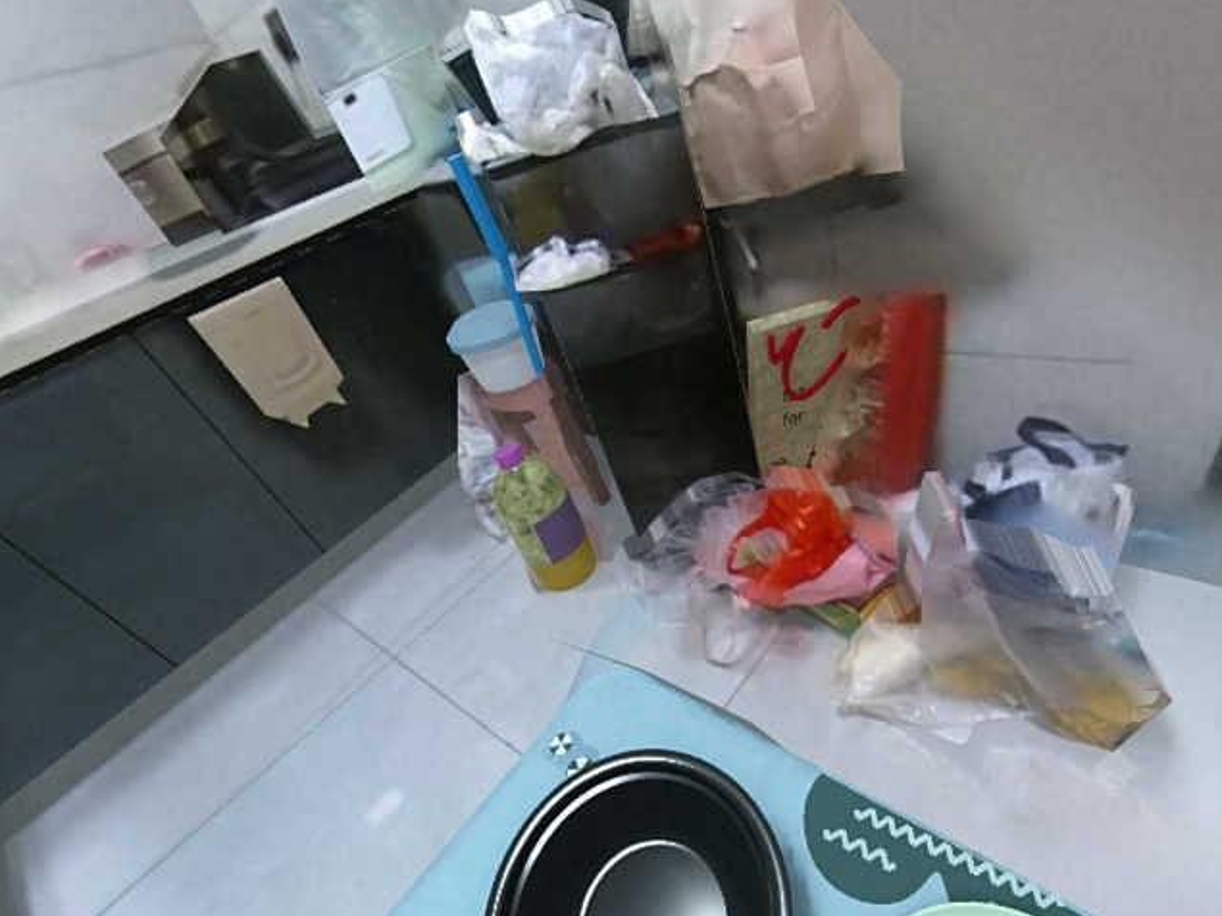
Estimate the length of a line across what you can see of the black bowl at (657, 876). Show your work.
Physical span ≈ 15.9 cm
Edges: (486, 904), (790, 904)
Span in pixels = 790 - 486 = 304 px
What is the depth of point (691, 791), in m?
0.34
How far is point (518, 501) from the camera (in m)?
1.08
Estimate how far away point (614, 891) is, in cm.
34.3
